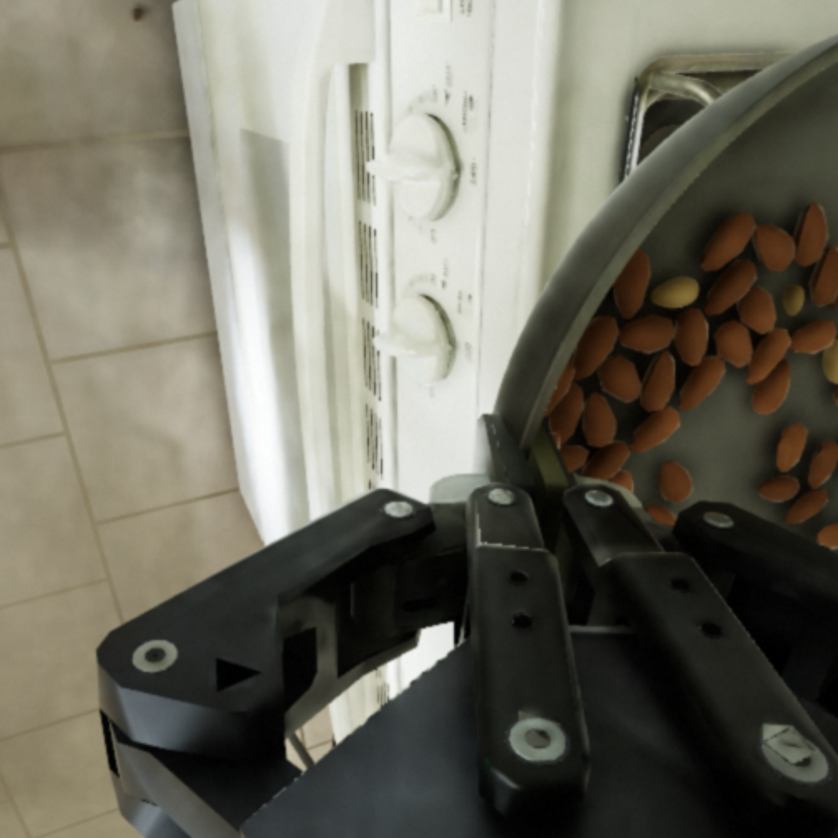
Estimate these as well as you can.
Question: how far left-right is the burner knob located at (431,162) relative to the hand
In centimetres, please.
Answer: Left by 0.7 cm.

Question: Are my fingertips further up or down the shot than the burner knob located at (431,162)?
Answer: Down.

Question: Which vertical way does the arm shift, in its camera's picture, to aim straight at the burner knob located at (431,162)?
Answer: Up.

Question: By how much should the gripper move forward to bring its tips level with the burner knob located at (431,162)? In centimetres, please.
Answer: ~22.5 cm.

